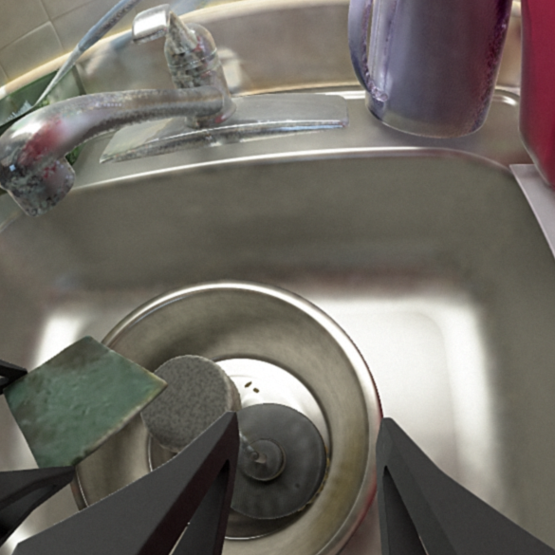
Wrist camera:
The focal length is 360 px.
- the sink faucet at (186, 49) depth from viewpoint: 23.5 cm
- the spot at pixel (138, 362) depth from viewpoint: 31.1 cm
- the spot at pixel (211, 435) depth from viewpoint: 8.5 cm
